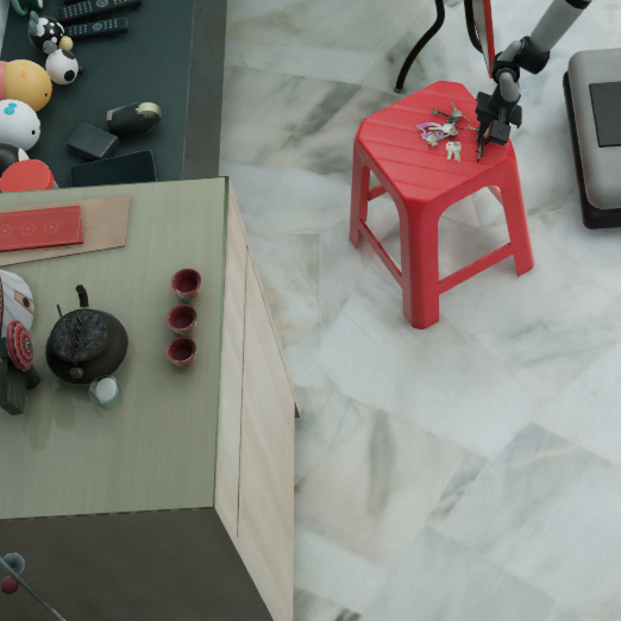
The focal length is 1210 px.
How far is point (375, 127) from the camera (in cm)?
270.8
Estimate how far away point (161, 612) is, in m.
2.175
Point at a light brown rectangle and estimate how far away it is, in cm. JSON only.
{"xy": [110, 214], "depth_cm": 204.9}
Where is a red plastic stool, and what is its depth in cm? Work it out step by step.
Location: (381, 135)
Edges: (384, 108), (476, 273)
Size in pixels = √((476 − 384)² + (273 − 108)²) = 189 px
True size ≈ 45.2 cm
Depth = focal length × true size / size in pixels = 1210 × 45.2 / 189 = 289.4 cm
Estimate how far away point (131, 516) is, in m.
1.781
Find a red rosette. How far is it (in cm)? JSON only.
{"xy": [20, 352], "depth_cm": 177.9}
